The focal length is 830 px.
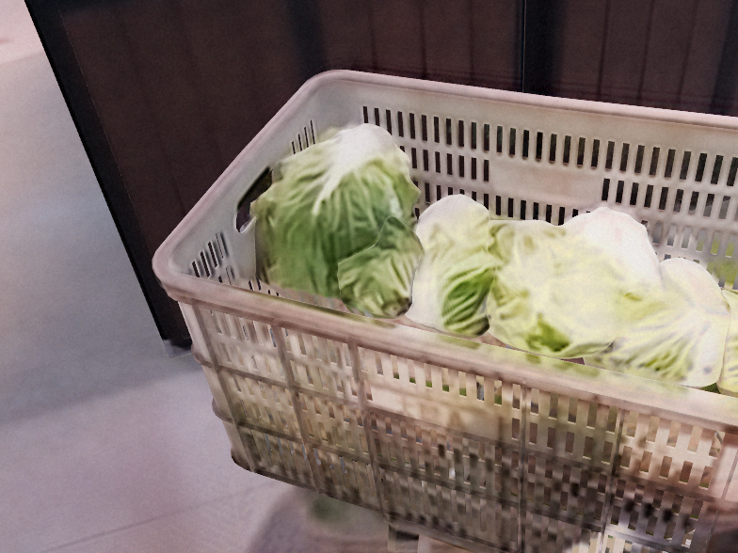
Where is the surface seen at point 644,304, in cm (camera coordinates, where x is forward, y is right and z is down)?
(80.2, 26.1, 2.7)

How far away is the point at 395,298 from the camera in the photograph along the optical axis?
837mm

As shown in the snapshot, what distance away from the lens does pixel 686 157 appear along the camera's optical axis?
1.763 metres

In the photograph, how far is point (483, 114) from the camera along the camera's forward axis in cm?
102.4

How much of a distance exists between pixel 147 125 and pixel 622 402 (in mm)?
952

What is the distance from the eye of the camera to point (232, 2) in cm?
127.8

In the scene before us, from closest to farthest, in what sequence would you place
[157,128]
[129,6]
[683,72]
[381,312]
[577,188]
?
[381,312] → [577,188] → [129,6] → [157,128] → [683,72]

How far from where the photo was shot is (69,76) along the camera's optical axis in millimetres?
1270

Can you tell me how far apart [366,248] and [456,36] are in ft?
2.024

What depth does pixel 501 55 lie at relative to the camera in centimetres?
147.7

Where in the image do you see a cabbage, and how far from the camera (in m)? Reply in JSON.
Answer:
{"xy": [586, 277], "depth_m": 0.845}

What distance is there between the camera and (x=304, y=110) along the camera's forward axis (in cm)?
106.1

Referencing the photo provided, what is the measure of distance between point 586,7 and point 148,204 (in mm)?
831

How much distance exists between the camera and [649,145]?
0.960 metres

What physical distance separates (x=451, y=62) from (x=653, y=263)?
67.3 centimetres

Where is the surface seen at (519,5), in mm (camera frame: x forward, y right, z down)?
(1426, 250, -454)

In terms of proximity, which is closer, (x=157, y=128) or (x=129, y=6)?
(x=129, y=6)

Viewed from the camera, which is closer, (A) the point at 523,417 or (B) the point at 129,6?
(A) the point at 523,417
